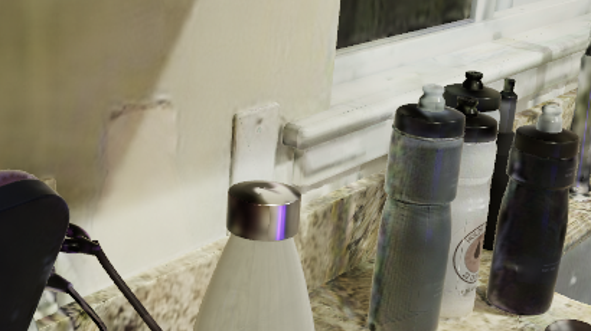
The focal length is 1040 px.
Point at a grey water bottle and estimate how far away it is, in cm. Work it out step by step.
Pixel: (404, 291)
Edge pixels: (377, 235), (449, 244)
Apparent size = √((449 − 377)² + (244 − 235)²) = 73 px
Actual size ≈ 7.0 cm
Depth = focal length × actual size / apparent size = 1040 × 7.0 / 73 = 99.7 cm
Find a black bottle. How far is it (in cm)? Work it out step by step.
Pixel: (528, 272)
Edge pixels: (495, 227), (564, 238)
Apparent size = √((564 − 495)² + (238 − 227)²) = 70 px
Actual size ≈ 7.2 cm
Depth = focal length × actual size / apparent size = 1040 × 7.2 / 70 = 107.0 cm
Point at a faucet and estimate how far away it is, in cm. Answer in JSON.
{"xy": [587, 120], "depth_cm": 151.7}
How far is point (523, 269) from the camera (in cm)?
111.3
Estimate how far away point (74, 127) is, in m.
0.83
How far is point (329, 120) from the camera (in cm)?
109.5
